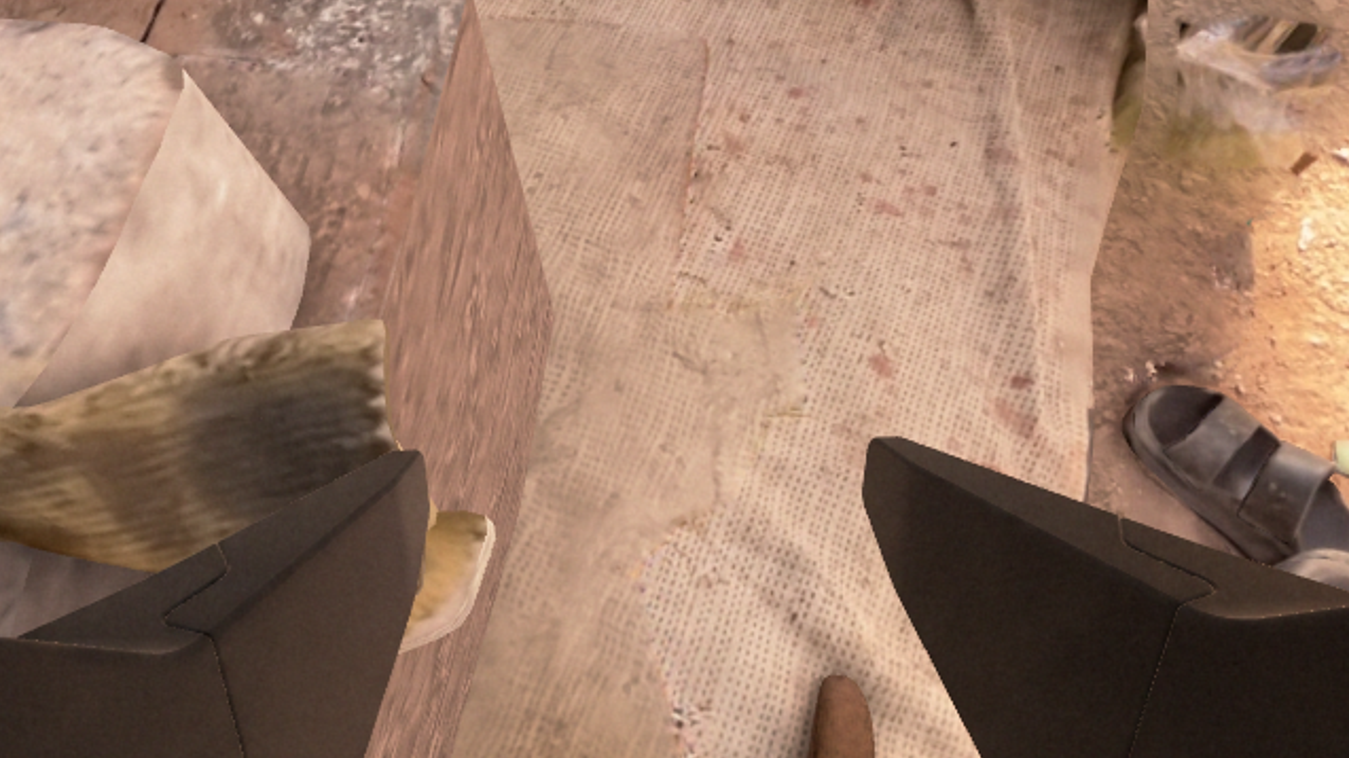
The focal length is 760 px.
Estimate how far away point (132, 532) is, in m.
0.151
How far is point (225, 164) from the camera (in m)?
0.188
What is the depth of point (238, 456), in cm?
15.3
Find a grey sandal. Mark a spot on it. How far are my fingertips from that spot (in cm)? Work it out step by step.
Where the fingertips would meet: pixel (646, 479), depth ≈ 10.9 cm
Grey sandal: pixel (1227, 445), depth ≈ 81.0 cm
Forward = object depth - fingertip depth = 81.0 - 10.9 = 70.1 cm
Right of the fingertips ≈ 65.7 cm
Down from the fingertips ≈ 4.1 cm
Distance = sqrt(forward^2 + right^2 + down^2) = sqrt(70.1^2 + 65.7^2 + 4.1^2) = 96.2 cm
